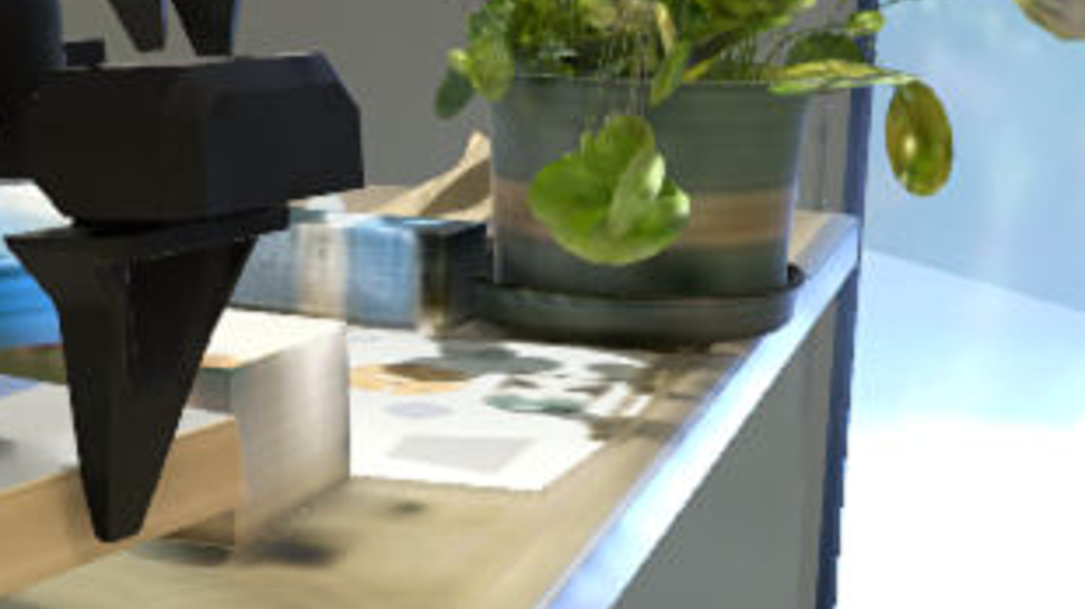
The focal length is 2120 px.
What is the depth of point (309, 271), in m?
0.89
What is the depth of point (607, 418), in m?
0.74
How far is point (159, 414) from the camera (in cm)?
45.4
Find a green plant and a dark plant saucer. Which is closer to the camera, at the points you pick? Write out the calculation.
Green plant: at (656, 190), depth ~ 70.5 cm
Dark plant saucer: at (540, 309), depth ~ 87.2 cm
Depths: 70.5 < 87.2
Closer: green plant
